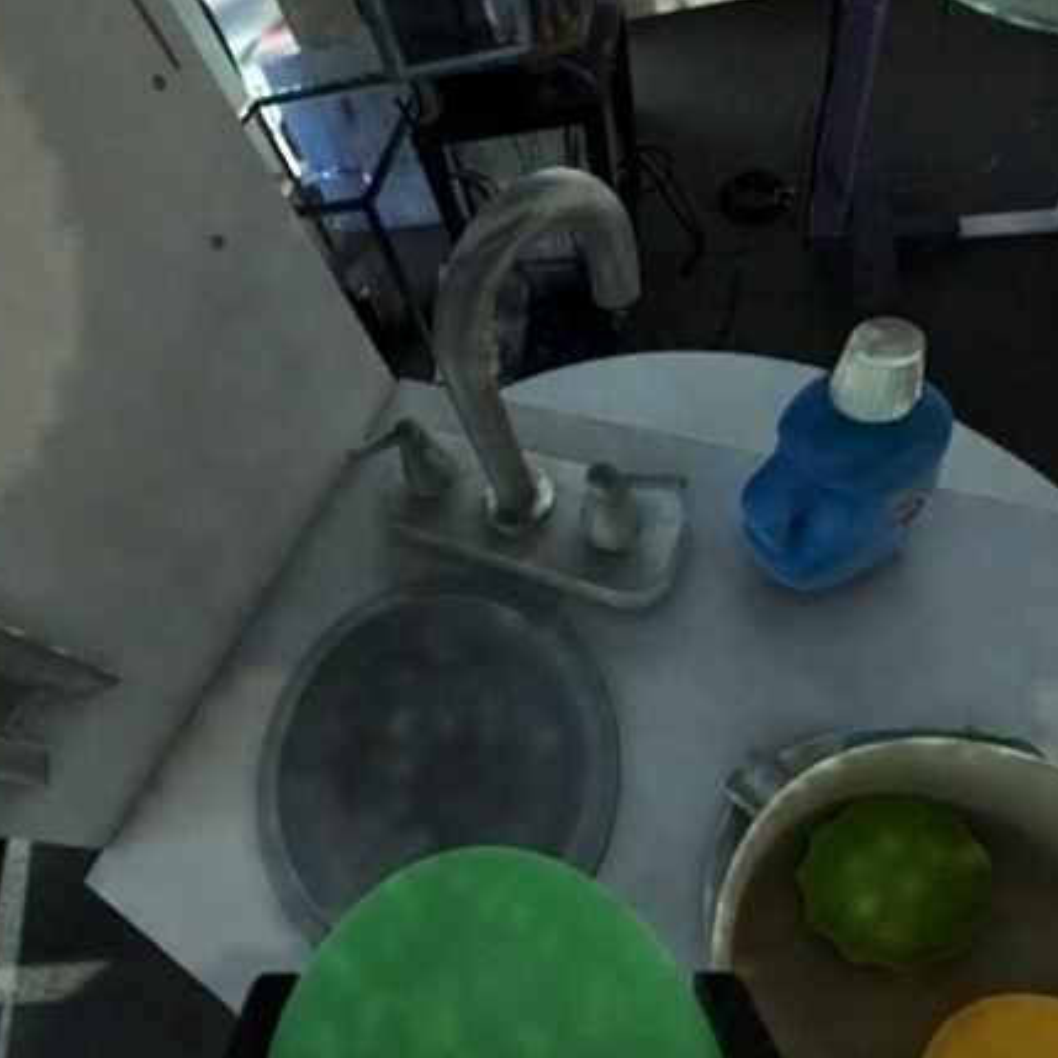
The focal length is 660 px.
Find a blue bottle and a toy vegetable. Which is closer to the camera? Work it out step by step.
Blue bottle: at (797, 521), depth ≈ 25.0 cm
Toy vegetable: at (889, 906), depth ≈ 17.3 cm
Comparison: 17.3 < 25.0
Closer: toy vegetable
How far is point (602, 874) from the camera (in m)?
0.246
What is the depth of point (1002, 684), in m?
0.245
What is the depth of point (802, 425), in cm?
22.1
